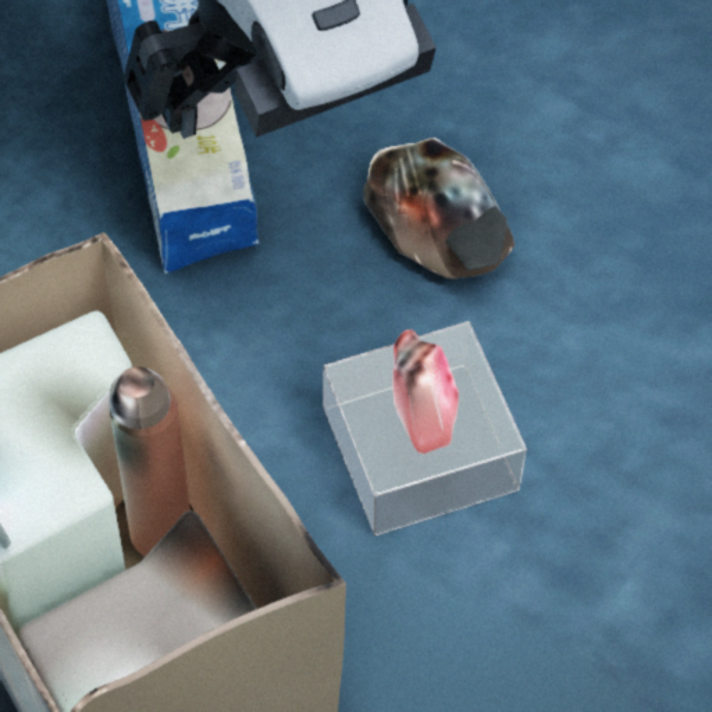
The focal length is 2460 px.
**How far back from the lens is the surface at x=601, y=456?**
129 centimeters

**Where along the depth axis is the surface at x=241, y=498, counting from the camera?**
116 centimeters

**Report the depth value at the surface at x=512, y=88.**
142 centimeters

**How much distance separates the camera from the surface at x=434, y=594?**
125 centimeters

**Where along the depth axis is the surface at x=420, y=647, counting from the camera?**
123 centimeters

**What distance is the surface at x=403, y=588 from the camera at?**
125 centimeters

